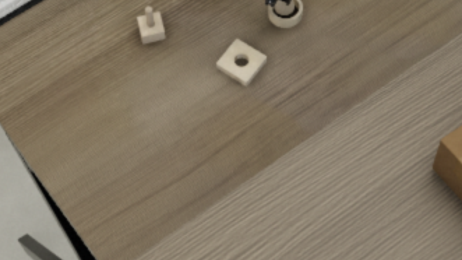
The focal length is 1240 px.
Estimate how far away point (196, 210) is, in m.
1.41
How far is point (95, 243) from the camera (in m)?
1.41
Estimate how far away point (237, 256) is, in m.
1.24
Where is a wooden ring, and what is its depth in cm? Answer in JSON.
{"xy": [295, 20], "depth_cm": 149.3}
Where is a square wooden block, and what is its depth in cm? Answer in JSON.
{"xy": [257, 62], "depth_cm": 147.5}
